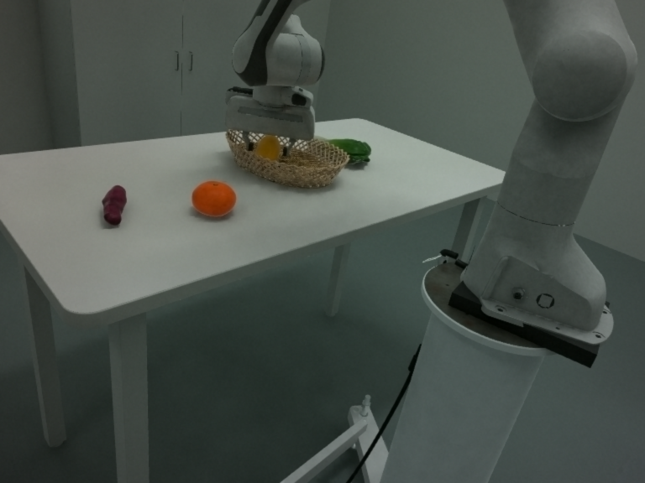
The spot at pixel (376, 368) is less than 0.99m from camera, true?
Nope
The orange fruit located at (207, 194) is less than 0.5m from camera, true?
Nope
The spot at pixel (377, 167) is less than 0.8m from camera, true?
Nope
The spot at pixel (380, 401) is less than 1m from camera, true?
Nope
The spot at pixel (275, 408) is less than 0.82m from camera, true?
Nope
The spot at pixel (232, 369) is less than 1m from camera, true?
Nope
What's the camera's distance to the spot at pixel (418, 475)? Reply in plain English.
Looks like 0.87m.
